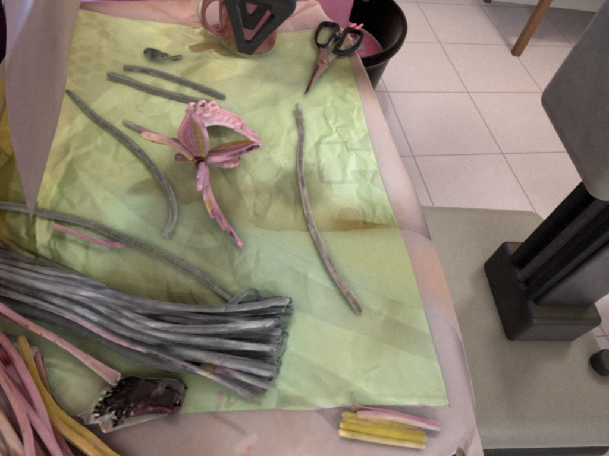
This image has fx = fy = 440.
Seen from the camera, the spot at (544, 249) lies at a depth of 0.670 meters.
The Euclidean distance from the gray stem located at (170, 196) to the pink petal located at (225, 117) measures 0.130 meters.
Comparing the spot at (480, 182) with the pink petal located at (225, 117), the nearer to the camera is the pink petal located at (225, 117).
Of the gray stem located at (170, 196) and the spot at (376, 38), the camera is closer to the gray stem located at (170, 196).
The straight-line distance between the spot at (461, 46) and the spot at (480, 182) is 0.718 meters.
